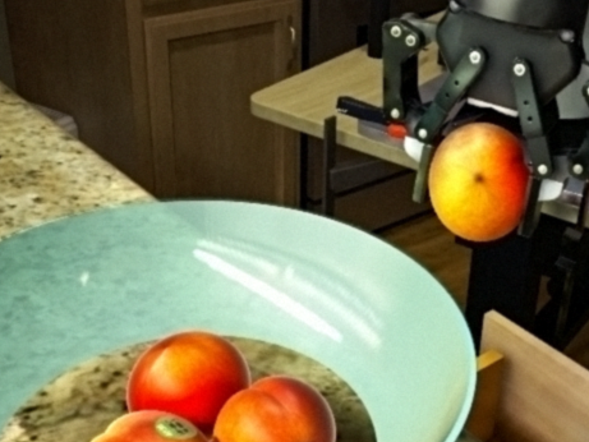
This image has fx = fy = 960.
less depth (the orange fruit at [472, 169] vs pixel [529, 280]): The orange fruit at [472, 169].
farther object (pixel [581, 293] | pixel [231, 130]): Pixel [231, 130].
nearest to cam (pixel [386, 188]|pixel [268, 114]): Pixel [268, 114].
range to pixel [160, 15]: 1.96 metres.
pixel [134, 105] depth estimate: 2.01 metres.
